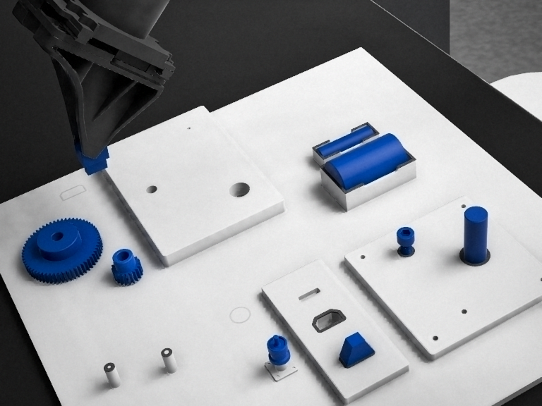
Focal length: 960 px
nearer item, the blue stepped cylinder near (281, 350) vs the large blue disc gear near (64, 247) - The blue stepped cylinder
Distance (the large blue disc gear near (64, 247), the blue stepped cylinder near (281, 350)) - 205 mm
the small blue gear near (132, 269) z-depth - 720 mm
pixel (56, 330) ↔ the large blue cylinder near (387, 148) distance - 287 mm
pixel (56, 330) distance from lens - 700 mm
